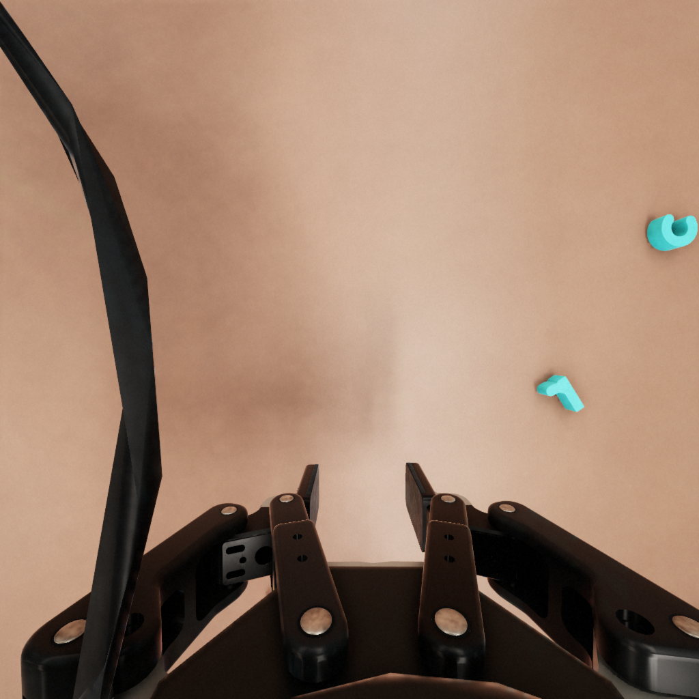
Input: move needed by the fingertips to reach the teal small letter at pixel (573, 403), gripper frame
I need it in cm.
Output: right 14.4 / up 2.8 / forward 5.6
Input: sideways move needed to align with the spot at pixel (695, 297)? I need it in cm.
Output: right 24.1
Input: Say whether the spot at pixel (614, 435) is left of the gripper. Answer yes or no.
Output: no
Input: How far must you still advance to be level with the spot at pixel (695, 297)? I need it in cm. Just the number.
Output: 7.3
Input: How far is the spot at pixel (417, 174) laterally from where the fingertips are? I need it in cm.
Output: right 4.0
